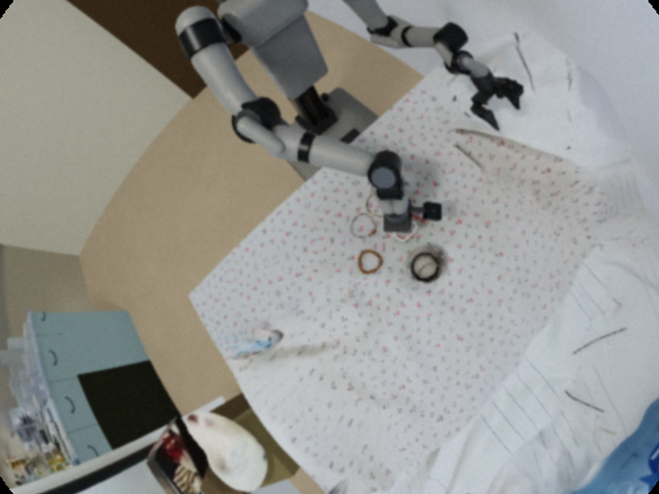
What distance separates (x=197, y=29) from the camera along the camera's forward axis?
14.64 inches

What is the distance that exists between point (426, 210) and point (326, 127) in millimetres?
812

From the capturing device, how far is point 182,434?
819 mm

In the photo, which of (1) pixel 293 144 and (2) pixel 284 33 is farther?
(2) pixel 284 33

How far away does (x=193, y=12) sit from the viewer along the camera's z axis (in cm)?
35.3

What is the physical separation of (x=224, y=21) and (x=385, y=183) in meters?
0.53

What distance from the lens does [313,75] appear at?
2.508 feet

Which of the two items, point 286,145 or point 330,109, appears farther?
point 330,109

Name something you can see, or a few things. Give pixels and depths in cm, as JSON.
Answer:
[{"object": "metal tin", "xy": [440, 261], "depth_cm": 72.5}]

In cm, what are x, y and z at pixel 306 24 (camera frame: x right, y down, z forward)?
(-6.3, -60.4, 58.1)

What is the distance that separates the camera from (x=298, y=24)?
56.6 centimetres

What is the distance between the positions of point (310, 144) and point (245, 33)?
13.29 inches

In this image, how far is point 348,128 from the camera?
4.009 feet

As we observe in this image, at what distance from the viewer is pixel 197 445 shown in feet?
2.71

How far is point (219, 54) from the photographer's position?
16.47 inches

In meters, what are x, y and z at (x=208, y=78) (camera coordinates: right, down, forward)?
(-0.238, -0.332, 0.440)

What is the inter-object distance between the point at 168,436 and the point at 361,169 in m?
1.13
